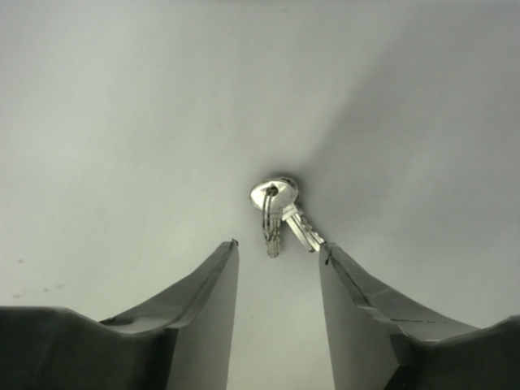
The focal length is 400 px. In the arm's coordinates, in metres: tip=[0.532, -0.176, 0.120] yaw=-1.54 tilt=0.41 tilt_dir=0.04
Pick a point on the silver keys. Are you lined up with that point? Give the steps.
Silver keys: pixel (278, 201)
Spot straight below the gripper: (277, 194)
Error right in the picture ~ 0.001 m
Error up in the picture ~ -0.003 m
Picture right, in the arm's axes = (cos(yaw), sin(yaw)) = (cos(-1.54), sin(-1.54)) = (0.031, -1.000)
Picture up, in the arm's axes = (-sin(yaw), cos(yaw)) = (1.000, 0.031)
Move = error right * picture right + error up * picture up = 0.001 * (0.031, -1.000) + (-0.003) * (1.000, 0.031) = (-0.003, -0.001) m
Goal = tip + move = (0.532, -0.176) + (-0.003, -0.001) = (0.529, -0.177) m
Length of the move = sqrt((-0.003)**2 + (-0.001)**2) = 0.003 m
Lined up (within 0.02 m)? 0.003 < 0.02, so yes
